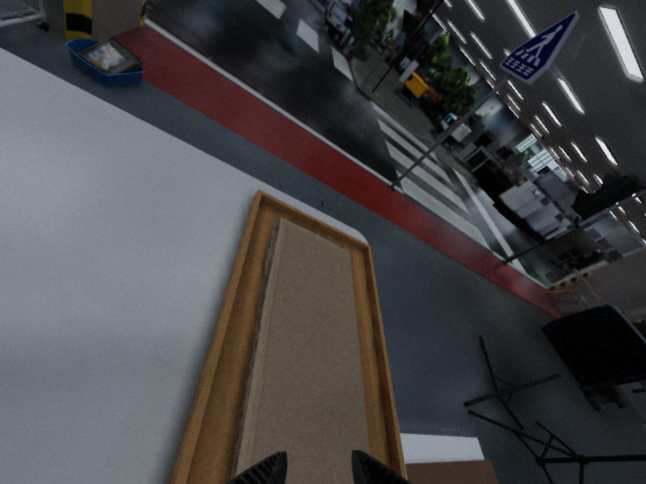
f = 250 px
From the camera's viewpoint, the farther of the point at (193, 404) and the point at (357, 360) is the point at (357, 360).
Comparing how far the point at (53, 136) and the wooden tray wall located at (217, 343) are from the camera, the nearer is the wooden tray wall located at (217, 343).
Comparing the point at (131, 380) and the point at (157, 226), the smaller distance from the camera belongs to the point at (131, 380).
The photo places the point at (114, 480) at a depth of 194 mm.
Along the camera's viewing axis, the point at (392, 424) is 335 mm out.
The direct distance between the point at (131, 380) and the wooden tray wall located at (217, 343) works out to 75 mm.
